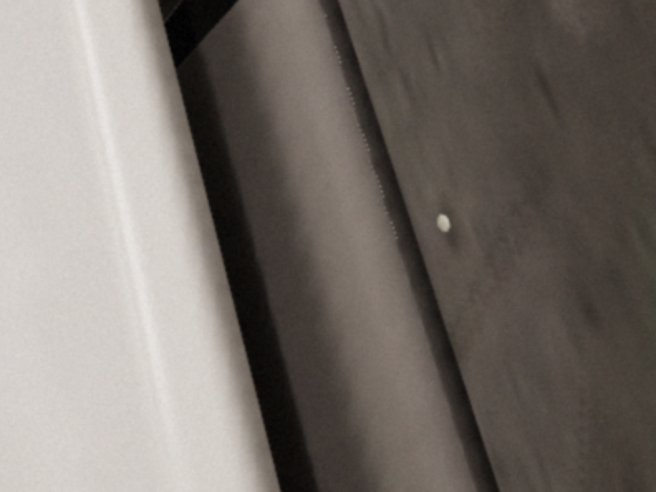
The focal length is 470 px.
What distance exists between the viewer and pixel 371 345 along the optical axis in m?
0.091

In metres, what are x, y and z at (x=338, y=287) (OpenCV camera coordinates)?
(0.004, 0.007, 0.096)

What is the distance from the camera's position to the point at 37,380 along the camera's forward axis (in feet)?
0.257

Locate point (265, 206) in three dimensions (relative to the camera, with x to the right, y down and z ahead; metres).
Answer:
(-0.012, -0.010, 0.110)

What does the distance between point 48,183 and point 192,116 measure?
0.166 ft

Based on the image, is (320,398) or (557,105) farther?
(320,398)

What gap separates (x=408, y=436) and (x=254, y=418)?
1.04 inches

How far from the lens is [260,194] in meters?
0.111

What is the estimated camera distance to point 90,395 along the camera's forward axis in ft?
0.266

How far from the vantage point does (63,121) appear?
87 millimetres

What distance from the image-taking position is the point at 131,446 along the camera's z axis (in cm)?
8.2

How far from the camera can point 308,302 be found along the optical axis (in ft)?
0.339

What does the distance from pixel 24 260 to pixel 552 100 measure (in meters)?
0.076

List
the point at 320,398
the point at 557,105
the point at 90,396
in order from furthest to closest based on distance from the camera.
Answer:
the point at 320,398 > the point at 90,396 > the point at 557,105

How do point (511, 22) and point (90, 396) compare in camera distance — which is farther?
point (90, 396)

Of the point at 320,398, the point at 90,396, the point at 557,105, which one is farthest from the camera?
the point at 320,398

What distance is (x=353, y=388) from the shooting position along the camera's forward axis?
0.097 meters

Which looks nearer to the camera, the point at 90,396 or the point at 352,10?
the point at 352,10

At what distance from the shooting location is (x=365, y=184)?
0.281ft

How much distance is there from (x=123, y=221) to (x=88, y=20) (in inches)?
1.47

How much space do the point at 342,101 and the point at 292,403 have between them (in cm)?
6.6

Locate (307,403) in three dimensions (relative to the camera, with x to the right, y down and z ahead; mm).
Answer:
(-2, 32, 109)

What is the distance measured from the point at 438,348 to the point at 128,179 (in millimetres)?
59
